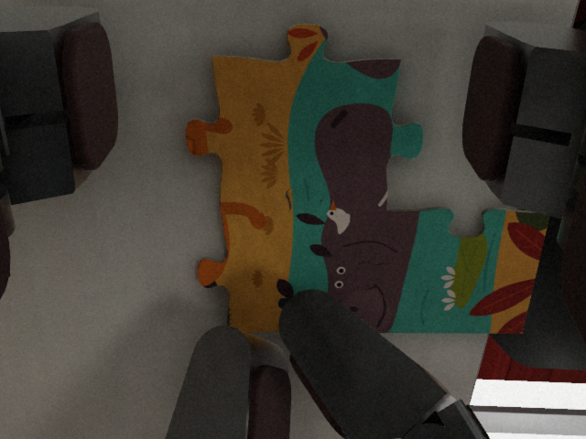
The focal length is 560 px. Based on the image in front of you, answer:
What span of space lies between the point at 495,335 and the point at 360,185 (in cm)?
67.6

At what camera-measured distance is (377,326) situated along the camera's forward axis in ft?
0.699

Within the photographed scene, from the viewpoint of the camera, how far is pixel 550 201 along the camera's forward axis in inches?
4.45

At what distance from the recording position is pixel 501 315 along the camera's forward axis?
0.692 feet

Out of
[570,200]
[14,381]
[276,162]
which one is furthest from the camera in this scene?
[14,381]

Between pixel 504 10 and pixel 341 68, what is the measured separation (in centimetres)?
5.2

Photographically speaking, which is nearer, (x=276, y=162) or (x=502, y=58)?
(x=502, y=58)

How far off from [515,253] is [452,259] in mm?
23

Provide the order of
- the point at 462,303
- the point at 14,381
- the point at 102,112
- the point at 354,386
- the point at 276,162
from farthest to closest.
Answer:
the point at 14,381
the point at 462,303
the point at 276,162
the point at 354,386
the point at 102,112

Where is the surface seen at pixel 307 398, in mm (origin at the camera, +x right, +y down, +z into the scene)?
(6, 75, 233)

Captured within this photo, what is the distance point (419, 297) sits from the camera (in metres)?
0.207

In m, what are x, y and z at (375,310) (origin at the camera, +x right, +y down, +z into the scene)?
(0.031, 0.034, 0.210)

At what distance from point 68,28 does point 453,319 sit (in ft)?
0.538

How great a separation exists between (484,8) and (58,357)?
7.86 inches

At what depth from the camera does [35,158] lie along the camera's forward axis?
112 mm

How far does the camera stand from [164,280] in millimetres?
207

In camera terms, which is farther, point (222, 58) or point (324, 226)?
point (324, 226)

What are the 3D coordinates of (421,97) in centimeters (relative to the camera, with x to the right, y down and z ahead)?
(4.1, -3.9, 17.7)

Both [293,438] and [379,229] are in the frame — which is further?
[293,438]

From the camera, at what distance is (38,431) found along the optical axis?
241mm

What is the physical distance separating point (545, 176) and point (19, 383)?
214 mm

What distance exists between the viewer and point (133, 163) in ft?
0.614

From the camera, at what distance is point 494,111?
11.8 centimetres
